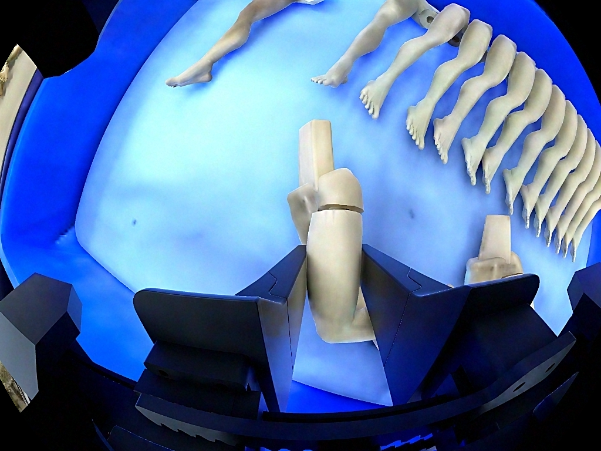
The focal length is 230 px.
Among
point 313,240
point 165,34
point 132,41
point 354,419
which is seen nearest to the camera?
point 354,419

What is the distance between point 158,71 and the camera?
6.67 inches

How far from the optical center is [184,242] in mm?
163

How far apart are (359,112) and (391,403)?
0.247m

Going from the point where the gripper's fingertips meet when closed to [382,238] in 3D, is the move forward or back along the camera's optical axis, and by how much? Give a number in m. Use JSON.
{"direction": "forward", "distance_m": 0.045}

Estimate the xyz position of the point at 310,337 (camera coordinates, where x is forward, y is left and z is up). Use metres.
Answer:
(0.157, -0.008, -0.083)

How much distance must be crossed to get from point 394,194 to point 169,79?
196 mm

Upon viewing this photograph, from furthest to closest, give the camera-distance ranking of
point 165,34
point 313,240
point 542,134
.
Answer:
point 165,34 → point 542,134 → point 313,240

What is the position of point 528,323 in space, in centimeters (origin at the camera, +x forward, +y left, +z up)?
(3.1, -5.2, -2.2)

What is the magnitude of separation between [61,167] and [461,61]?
1.224 feet

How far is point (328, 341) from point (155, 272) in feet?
0.499

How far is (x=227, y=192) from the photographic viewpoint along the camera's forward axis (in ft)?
0.532

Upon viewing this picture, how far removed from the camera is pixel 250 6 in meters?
0.139

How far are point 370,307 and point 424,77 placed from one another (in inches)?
7.74

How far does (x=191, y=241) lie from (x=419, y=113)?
195 millimetres

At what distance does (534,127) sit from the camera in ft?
0.492

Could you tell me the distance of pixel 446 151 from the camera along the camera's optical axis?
0.145 metres

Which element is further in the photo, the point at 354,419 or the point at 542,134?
the point at 542,134

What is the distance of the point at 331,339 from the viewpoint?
3.47 inches

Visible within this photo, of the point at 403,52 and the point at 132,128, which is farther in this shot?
the point at 132,128

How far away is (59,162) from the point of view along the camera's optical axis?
13.2cm

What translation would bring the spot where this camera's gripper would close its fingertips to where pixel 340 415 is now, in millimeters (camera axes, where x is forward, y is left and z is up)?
(-75, 5, -25)

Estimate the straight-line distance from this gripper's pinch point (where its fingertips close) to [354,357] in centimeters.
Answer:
10.2

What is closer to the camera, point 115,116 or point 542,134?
point 542,134

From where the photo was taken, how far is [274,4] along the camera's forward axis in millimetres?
146

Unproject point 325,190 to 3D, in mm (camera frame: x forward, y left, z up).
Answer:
(103, -11, 16)

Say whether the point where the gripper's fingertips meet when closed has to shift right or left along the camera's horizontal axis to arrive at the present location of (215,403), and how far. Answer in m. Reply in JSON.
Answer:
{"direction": "left", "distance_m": 0.030}
